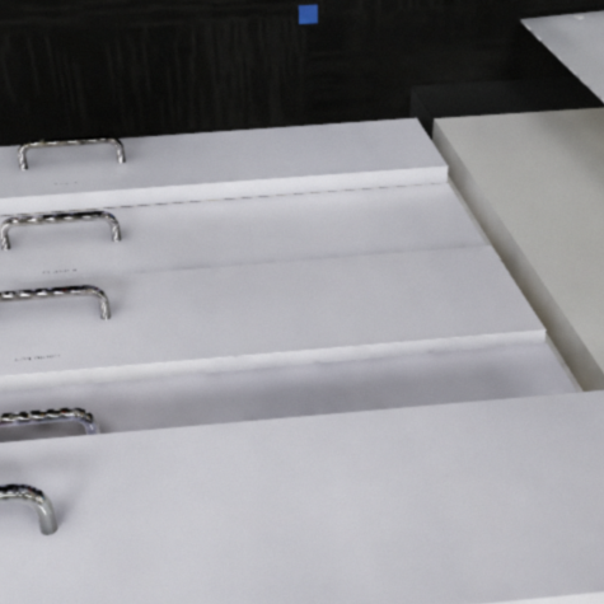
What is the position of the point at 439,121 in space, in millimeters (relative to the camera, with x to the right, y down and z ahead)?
(157, -207, 1030)

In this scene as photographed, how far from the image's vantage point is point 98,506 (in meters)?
0.441

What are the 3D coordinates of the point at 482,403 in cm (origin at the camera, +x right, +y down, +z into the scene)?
(10.1, 5.7, 50.6)

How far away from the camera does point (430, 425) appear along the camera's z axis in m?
0.491

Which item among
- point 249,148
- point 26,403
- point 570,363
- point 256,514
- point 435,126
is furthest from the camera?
point 435,126

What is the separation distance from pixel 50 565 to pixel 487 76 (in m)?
0.910

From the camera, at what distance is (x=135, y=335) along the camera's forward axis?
0.679m

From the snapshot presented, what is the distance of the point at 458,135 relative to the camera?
995mm

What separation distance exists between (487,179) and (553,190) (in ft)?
0.211

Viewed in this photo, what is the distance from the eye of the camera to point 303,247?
80.5 cm

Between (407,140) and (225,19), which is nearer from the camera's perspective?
(407,140)

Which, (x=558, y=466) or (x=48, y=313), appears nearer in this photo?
(x=558, y=466)

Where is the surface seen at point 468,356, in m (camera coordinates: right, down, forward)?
(0.122, 0.040, 0.662)

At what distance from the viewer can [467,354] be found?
0.665 meters

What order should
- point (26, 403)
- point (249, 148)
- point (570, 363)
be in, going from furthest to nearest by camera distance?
point (249, 148) → point (570, 363) → point (26, 403)

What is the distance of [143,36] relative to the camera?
1.061m

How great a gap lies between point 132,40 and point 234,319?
0.515 m

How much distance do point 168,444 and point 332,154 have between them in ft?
1.711

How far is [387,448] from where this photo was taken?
47.5 cm

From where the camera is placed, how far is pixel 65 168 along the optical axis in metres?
0.921

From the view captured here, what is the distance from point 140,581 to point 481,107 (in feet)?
2.654

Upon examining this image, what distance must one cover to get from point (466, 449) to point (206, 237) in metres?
0.415
